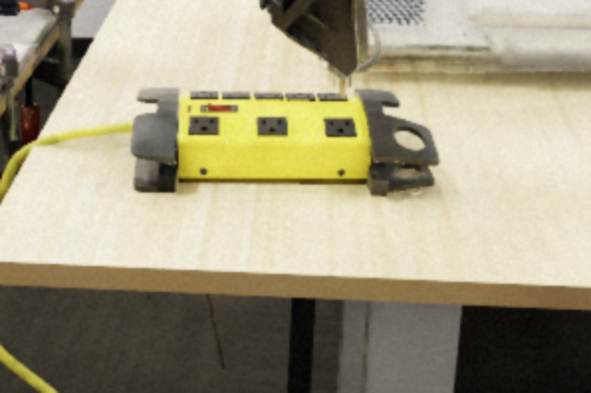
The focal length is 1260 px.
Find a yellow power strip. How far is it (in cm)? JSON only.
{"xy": [336, 143], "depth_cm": 103.7}
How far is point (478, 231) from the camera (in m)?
0.98
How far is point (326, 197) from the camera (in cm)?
102.6
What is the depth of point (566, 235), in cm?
97.7
